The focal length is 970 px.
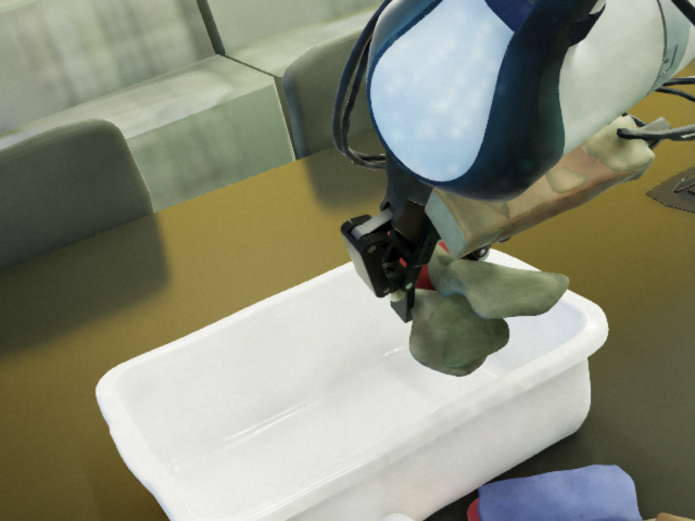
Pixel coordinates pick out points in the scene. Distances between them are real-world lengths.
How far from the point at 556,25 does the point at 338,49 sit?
1203 millimetres

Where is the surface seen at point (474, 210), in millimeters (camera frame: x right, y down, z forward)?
(68, -27, 521)

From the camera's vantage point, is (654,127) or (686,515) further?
(686,515)

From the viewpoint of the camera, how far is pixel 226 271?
121.4cm

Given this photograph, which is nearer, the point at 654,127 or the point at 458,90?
the point at 458,90

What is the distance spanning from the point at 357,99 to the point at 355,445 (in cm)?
83.9

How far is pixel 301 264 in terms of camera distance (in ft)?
3.890

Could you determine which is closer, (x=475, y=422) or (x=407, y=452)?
(x=407, y=452)

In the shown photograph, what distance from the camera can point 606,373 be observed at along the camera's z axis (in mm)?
857

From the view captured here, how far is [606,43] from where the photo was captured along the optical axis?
40.8 cm

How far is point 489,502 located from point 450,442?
0.051 m

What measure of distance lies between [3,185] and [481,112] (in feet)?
3.668

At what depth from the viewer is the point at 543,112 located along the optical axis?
15.15 inches

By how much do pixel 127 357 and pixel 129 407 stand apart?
244 mm

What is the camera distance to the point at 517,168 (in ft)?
1.320

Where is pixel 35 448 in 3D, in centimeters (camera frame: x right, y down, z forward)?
(-30.6, 18.5, 95.3)

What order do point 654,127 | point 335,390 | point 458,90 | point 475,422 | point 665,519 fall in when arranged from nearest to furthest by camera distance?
1. point 458,90
2. point 654,127
3. point 665,519
4. point 475,422
5. point 335,390

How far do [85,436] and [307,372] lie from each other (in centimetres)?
23.4

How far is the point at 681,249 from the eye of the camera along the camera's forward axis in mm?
1018

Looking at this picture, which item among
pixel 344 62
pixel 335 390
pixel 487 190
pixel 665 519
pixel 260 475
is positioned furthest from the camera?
pixel 344 62

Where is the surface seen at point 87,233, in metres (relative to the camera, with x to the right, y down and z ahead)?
(-0.387, -0.040, 1.445)

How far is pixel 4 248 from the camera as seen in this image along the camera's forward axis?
4.585 ft

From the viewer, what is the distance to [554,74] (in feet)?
1.232
